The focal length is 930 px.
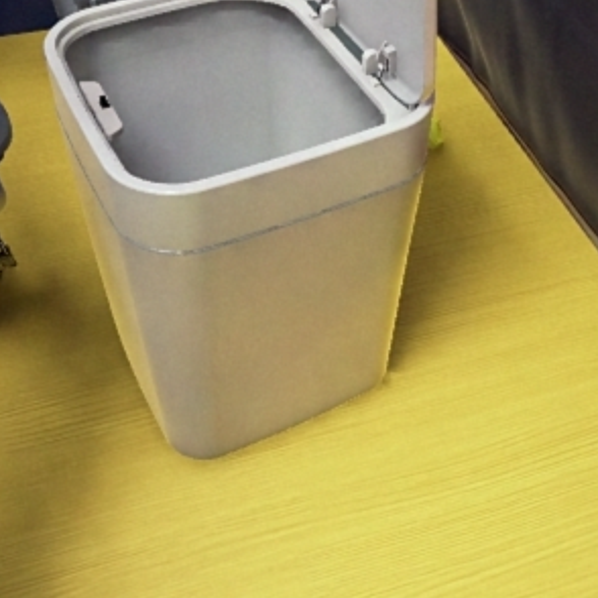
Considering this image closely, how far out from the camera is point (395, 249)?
2.154 feet

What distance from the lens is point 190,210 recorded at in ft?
1.764

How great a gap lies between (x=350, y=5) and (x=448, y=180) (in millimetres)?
372

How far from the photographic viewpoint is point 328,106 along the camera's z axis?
30.12 inches

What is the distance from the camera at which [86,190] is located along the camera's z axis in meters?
0.637

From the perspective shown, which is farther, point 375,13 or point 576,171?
point 576,171

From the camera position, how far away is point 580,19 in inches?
27.84

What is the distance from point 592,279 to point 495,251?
0.097m

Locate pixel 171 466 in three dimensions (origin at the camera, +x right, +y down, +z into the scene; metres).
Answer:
(-0.098, 0.129, 0.750)

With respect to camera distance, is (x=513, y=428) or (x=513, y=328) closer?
(x=513, y=428)

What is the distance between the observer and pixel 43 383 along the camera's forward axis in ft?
2.643

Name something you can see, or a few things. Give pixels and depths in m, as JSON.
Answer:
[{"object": "grey garbage bin", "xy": [285, 82], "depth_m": 0.772}]

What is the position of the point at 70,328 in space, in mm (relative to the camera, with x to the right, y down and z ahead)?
(-202, 24, 845)

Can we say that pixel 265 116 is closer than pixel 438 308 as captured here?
Yes

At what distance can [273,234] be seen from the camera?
0.580m

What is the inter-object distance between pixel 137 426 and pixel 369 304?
224 millimetres

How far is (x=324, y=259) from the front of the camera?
623mm

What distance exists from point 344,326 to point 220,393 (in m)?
0.103
